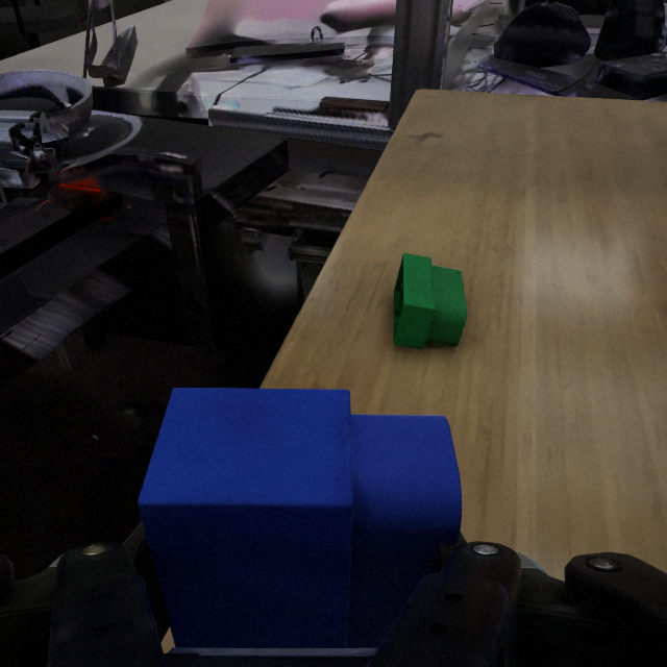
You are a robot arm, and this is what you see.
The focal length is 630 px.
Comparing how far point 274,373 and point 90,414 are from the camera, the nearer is point 274,373.
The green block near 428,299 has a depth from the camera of 14.9 inches.
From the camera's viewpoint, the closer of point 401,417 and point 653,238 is point 401,417.
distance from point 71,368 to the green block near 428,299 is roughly 56.9 inches
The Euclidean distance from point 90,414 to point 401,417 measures 58.6 inches.
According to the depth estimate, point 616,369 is 14.7 inches from the camera.
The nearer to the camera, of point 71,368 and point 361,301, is point 361,301.
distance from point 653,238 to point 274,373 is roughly 13.2 inches
